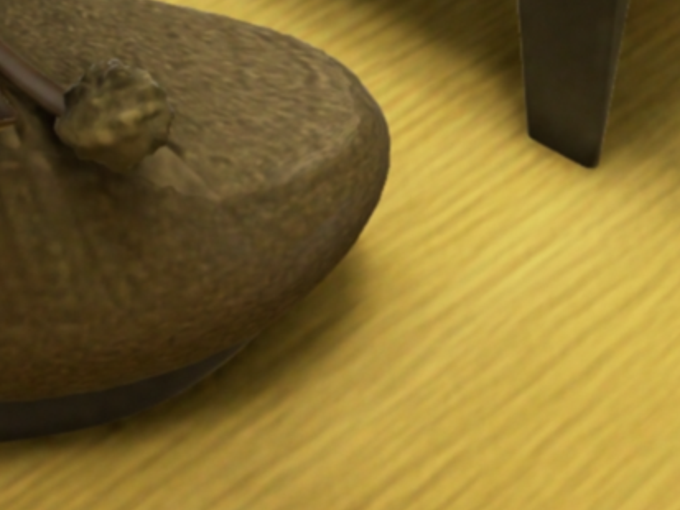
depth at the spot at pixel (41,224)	0.418 m
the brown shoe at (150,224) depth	0.431 m
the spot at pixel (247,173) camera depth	0.442 m
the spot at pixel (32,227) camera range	0.417 m
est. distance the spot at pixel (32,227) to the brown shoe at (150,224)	0.025 m
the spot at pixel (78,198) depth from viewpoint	0.421 m
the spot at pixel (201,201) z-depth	0.436 m
